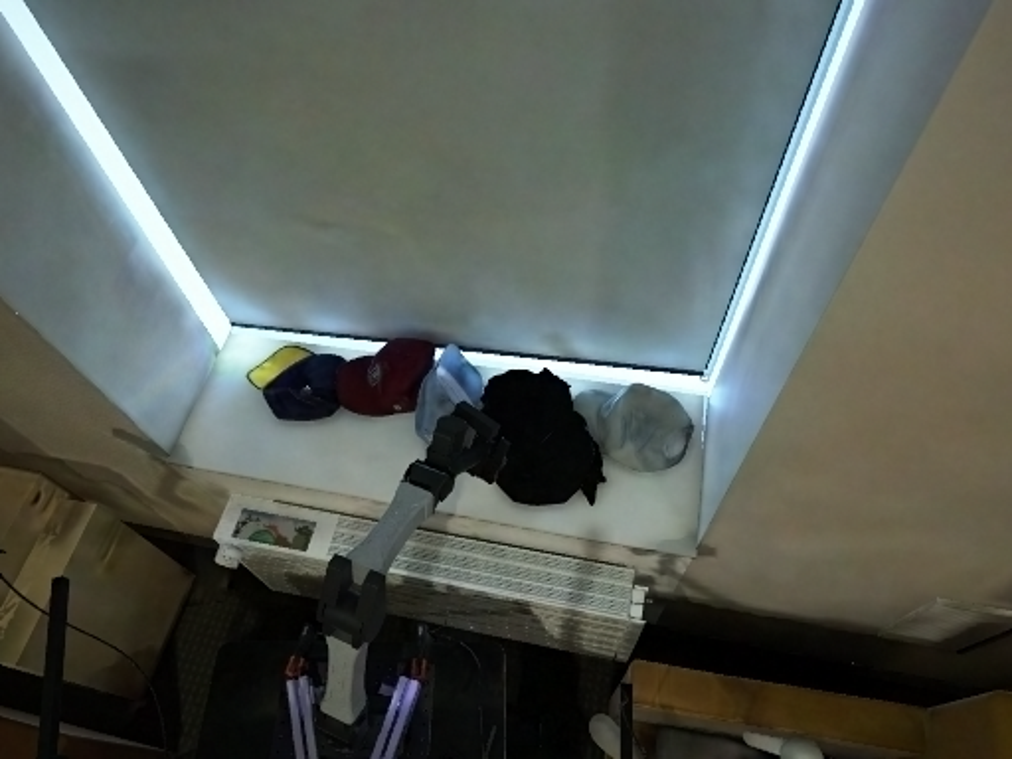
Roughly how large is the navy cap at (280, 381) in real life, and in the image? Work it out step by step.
Actual span ≈ 21.4 cm
Edge pixels: (247, 377), (335, 389)
Apparent span = sqrt((335 - 247)^2 + (389 - 377)^2) = 89 px
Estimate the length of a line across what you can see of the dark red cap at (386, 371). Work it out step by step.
Actual span ≈ 17.0 cm
Edge pixels: (386, 343), (386, 414)
Apparent span = 414 - 343 = 71 px
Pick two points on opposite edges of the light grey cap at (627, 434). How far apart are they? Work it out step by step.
Actual span ≈ 18.9 cm
Edge pixels: (618, 462), (644, 383)
Apparent span = sqrt((644 - 618)^2 + (462 - 383)^2) = 83 px
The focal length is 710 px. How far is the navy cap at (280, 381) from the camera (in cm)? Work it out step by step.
Depth = focal length * actual span / apparent span = 710 * 21.4 / 89 = 170.7 cm
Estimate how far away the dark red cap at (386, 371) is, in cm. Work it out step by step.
Depth = focal length * actual span / apparent span = 710 * 17.0 / 71 = 170.0 cm
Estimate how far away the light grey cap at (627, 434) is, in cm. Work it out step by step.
Depth = focal length * actual span / apparent span = 710 * 18.9 / 83 = 161.7 cm
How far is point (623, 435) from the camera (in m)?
1.589
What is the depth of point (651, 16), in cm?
97.0
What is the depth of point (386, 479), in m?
1.627
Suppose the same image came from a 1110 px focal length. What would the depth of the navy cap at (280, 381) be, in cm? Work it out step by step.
Depth = focal length * actual span / apparent span = 1110 * 21.4 / 89 = 266.9 cm
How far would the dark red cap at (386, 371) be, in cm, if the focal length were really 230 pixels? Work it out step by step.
Depth = focal length * actual span / apparent span = 230 * 17.0 / 71 = 55.1 cm
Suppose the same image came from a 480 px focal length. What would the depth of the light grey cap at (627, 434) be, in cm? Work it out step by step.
Depth = focal length * actual span / apparent span = 480 * 18.9 / 83 = 109.3 cm
